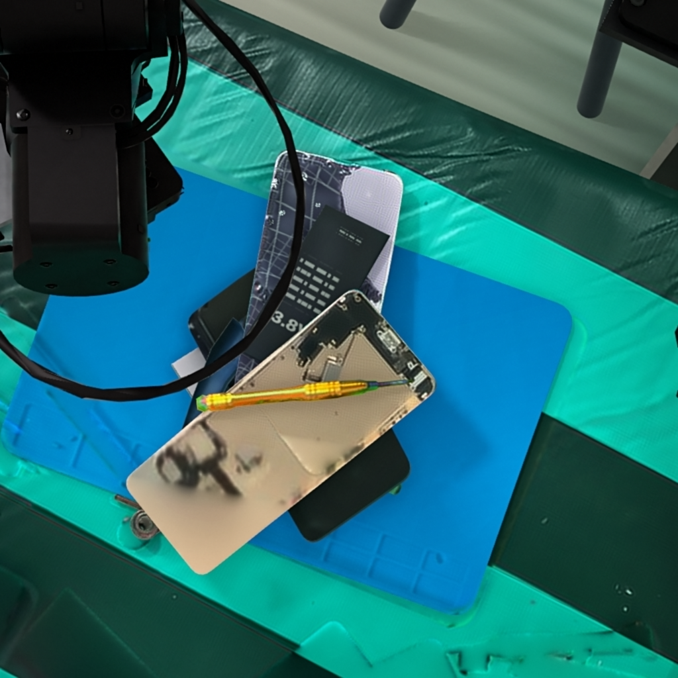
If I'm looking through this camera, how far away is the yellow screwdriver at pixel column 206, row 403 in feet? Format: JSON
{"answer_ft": 4.3}
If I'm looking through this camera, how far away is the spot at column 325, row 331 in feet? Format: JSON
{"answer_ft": 4.3}
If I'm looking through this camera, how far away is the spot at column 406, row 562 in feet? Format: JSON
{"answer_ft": 4.5}
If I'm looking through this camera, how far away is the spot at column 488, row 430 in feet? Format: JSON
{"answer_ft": 4.5}
